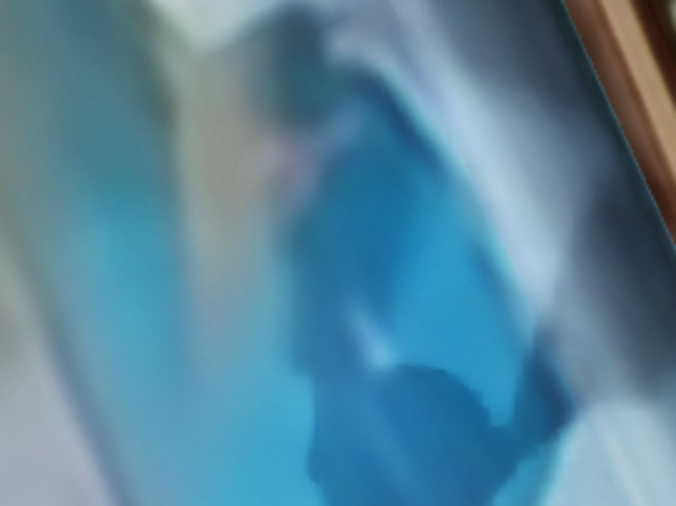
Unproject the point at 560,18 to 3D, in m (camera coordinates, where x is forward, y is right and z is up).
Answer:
(0.245, 0.028, 0.029)

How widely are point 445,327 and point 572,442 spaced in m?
0.023

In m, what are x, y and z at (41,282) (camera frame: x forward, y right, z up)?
(0.256, -0.040, -0.004)

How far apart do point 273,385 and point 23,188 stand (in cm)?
4.3

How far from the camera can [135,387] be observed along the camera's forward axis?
25.7 centimetres

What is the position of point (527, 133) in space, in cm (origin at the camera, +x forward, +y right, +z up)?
(25.0, 2.4, 1.5)

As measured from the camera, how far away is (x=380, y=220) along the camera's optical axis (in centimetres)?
25.6

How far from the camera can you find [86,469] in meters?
0.258

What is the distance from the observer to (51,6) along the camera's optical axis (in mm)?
253

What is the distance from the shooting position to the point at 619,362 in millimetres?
253

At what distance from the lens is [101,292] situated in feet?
0.840

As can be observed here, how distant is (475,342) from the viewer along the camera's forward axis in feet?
0.843

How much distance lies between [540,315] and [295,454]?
1.48 inches

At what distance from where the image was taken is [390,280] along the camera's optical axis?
0.256 metres

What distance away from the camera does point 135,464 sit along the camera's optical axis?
10.15 inches
